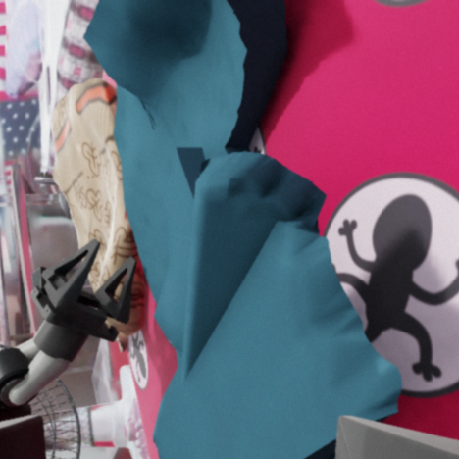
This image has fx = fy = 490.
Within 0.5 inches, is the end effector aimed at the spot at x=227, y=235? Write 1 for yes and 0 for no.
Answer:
0
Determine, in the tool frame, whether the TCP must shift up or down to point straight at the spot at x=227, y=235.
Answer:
up
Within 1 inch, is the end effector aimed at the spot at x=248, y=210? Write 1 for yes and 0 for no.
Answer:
0
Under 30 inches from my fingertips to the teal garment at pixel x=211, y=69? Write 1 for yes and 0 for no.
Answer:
1
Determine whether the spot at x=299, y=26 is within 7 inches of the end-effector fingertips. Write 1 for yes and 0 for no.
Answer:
0
